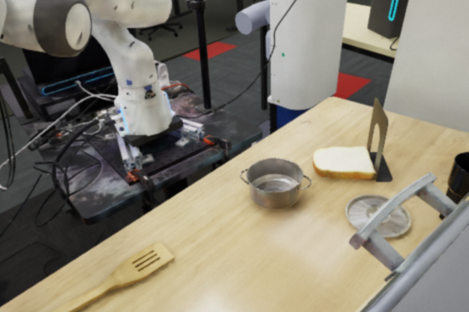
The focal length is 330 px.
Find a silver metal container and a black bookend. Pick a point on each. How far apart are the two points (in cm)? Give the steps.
Silver metal container: at (283, 184), depth ~ 75.4 cm
Black bookend: at (377, 159), depth ~ 72.2 cm
Offset in the image plane ~ 20.8 cm
Depth offset = 75.4 - 72.2 = 3.2 cm
Straight-line distance = sqrt(offset in the image plane**2 + depth offset**2) = sqrt(20.8**2 + 3.2**2) = 21.0 cm
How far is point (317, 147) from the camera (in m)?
0.865
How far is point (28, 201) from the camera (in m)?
2.027
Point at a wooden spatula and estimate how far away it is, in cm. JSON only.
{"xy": [126, 275], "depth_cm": 57.9}
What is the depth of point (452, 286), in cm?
25.8
